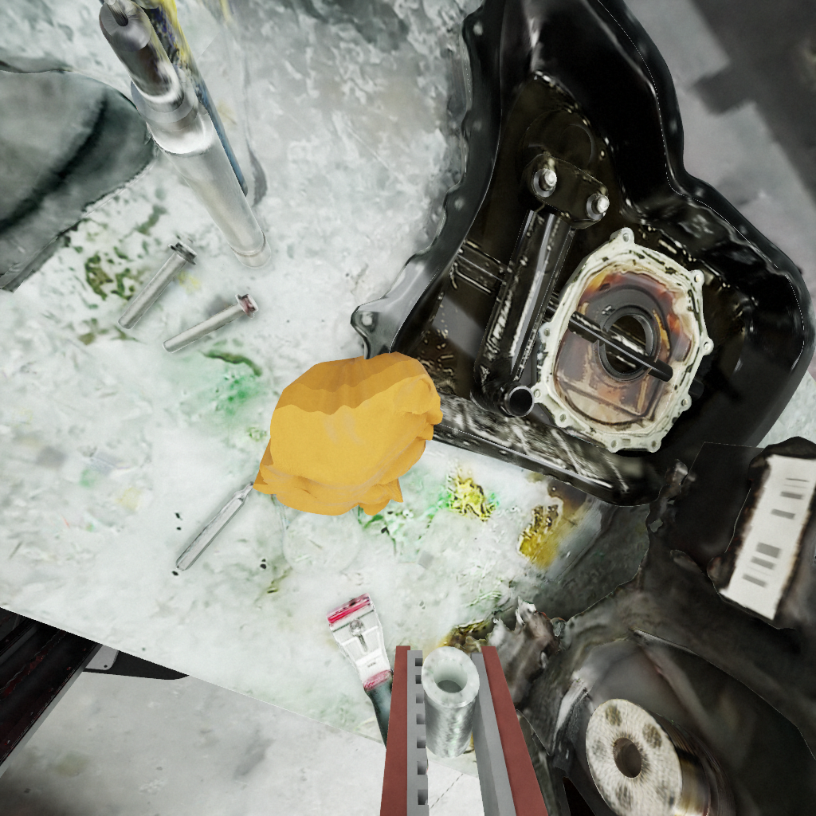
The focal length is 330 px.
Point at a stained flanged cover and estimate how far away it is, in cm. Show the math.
Pixel: (637, 282)
Edge pixels: (574, 436), (675, 261)
Size in pixels = √((675 - 574)² + (436 - 261)²) = 202 px
Actual size ≈ 18.1 cm
Depth = focal length · actual size / size in pixels = 330 · 18.1 / 202 = 29.6 cm
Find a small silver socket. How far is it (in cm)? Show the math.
Pixel: (457, 704)
Edge pixels: (450, 647), (450, 758)
Size in pixels = 758 - 647 = 111 px
Actual size ≈ 2.7 cm
Depth = focal length · actual size / size in pixels = 330 · 2.7 / 111 = 8.0 cm
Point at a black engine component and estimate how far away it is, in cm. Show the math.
Pixel: (531, 272)
Edge pixels: (515, 417), (574, 115)
Size in pixels = √((574 - 515)² + (417 - 115)²) = 308 px
Actual size ≈ 22.3 cm
Depth = focal length · actual size / size in pixels = 330 · 22.3 / 308 = 23.9 cm
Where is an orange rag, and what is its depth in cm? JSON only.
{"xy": [362, 454], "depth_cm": 16.7}
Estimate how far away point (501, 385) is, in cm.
23.3
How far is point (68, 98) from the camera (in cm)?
17.8
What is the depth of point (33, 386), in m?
0.211
